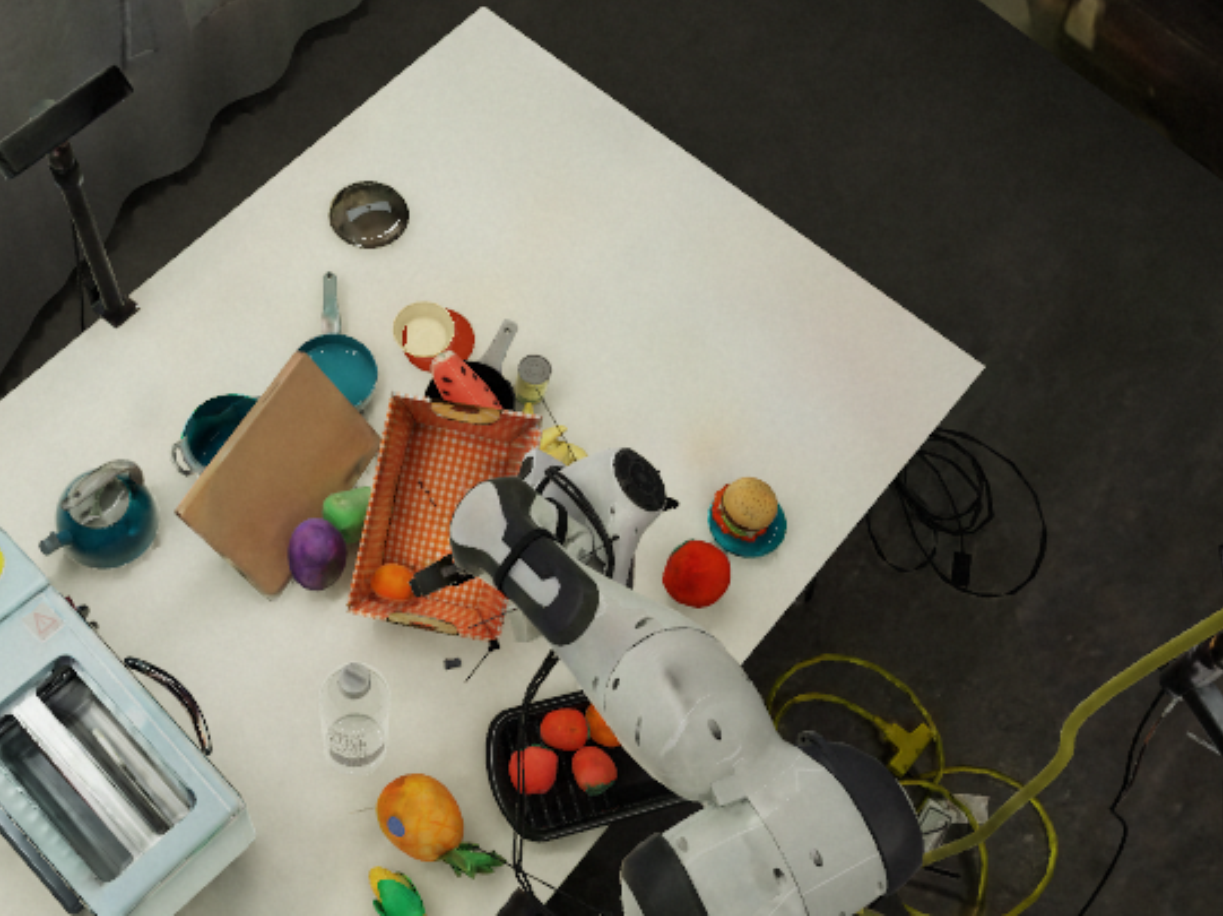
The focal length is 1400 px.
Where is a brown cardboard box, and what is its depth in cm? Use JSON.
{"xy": [317, 448], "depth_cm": 170.5}
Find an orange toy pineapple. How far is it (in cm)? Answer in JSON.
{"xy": [421, 806], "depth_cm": 150.8}
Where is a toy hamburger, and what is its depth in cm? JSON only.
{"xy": [744, 519], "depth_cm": 171.7}
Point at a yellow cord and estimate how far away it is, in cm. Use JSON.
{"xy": [1068, 733], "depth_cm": 105.8}
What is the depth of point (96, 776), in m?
1.399
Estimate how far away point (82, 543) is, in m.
1.639
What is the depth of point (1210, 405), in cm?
282.3
